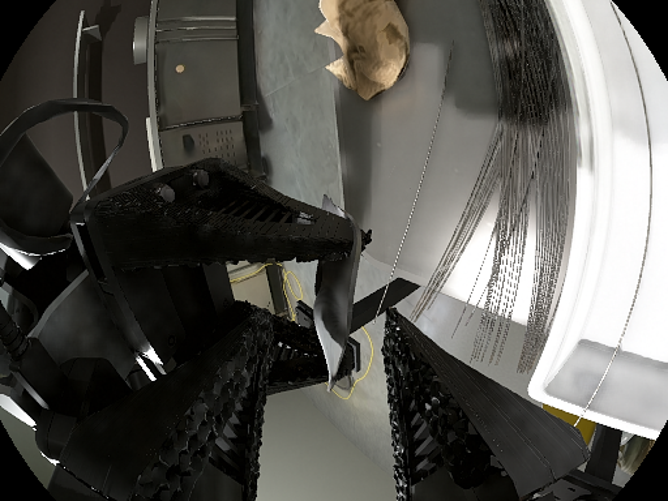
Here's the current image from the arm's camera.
As seen by the hand camera, should the hand move up or down to line up on the beige jagged chunk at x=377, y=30?
up

Report the horizontal and vertical correction that brings the gripper in line with the spot at x=382, y=149. Answer in centimetres. Number only. Positive means right and up.
6.2, 3.6

Tell me how much farther the gripper must advance to line up with the beige jagged chunk. Answer in centimetres. Number only.
20.4

What's the left/right, up/down, in/out move that gets the jaws onto the spot at x=579, y=112 in centimetres? Number only. Positive means right and up and forward.
14.1, 9.8, 3.8

How far from the tips of my gripper is the spot at x=603, y=172 in centimetres? Number only.
18.9

Quick one: depth of the spot at x=382, y=149 in centimetres? Number only.
28.4

